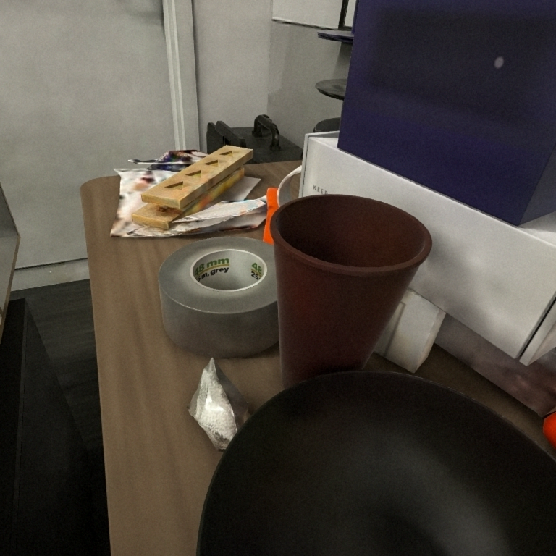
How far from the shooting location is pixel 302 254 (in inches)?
7.47

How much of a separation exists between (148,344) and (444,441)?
22.7 centimetres

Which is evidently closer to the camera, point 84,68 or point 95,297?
point 95,297

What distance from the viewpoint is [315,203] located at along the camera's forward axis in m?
0.251

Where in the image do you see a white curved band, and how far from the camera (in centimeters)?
(285, 190), 46.9 centimeters

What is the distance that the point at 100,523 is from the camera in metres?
0.893

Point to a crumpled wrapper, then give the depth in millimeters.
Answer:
[222,395], 231 millimeters

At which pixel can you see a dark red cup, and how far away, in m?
(361, 259), 0.266 m

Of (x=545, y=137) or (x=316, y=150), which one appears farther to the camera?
(x=316, y=150)

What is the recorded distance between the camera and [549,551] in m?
0.178

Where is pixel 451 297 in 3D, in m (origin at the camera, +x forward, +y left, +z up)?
(0.253, -0.113, -0.013)

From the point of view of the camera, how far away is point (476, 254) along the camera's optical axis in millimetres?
230

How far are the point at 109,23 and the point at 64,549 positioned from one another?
1429mm

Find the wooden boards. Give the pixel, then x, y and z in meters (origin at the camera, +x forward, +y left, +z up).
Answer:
(179, 200), at (0.439, 0.112, 0.088)

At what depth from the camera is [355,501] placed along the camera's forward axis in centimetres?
22.0

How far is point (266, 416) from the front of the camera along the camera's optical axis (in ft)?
0.660

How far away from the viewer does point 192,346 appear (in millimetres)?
305

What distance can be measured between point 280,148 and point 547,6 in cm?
109.9

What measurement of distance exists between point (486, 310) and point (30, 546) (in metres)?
0.559

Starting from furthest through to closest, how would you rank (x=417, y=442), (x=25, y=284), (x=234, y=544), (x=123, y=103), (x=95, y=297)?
(x=25, y=284) → (x=123, y=103) → (x=95, y=297) → (x=417, y=442) → (x=234, y=544)

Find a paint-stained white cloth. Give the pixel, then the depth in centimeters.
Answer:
[221,208], 47.7 centimeters

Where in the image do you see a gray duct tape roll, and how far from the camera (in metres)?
[237,279], 0.369 metres

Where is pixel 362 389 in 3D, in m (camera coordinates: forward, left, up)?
(0.227, -0.049, -0.065)
